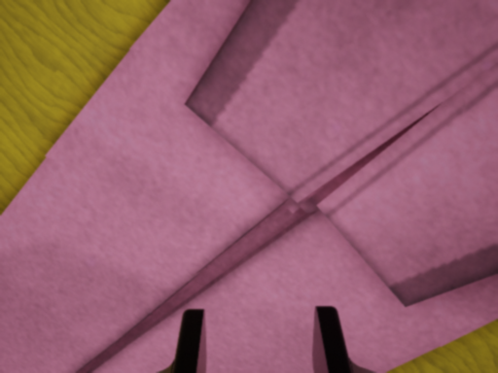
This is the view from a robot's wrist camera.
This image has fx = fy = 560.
L/R of point (349, 1) w.r.t. gripper: right
approach-axis distance from the fingertips to point (420, 265): 5.3 cm
wrist frame vert delta from the gripper axis to point (238, 58): 7.0 cm up
point (238, 58) lateral offset from jaws: 0.7 cm left
in-hand camera vertical offset from the gripper's centerline to point (349, 1): 9.0 cm up
approach-axis distance from the fingertips to point (238, 58): 6.5 cm
